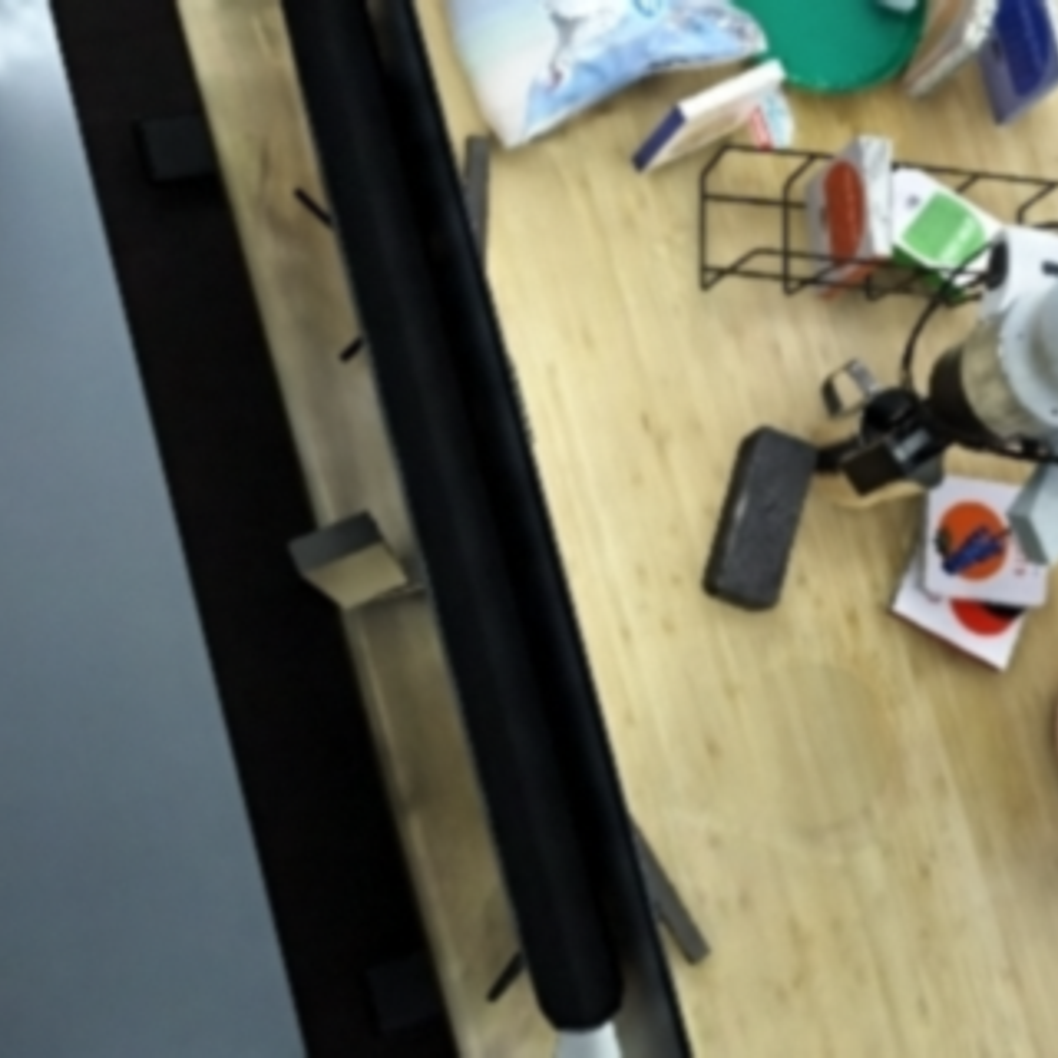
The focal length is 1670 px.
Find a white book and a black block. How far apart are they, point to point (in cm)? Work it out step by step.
White book: at (957, 623), depth ≈ 123.0 cm
Black block: at (752, 507), depth ≈ 117.5 cm
Offset across the image ≈ 17.6 cm
Depth offset = 123.0 − 117.5 = 5.5 cm
Distance = √(offset across the image² + depth offset²) = √(17.6² + 5.5²) = 18.4 cm
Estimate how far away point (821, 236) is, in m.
1.235
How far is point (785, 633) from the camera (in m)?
1.199
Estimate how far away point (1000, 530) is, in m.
1.239
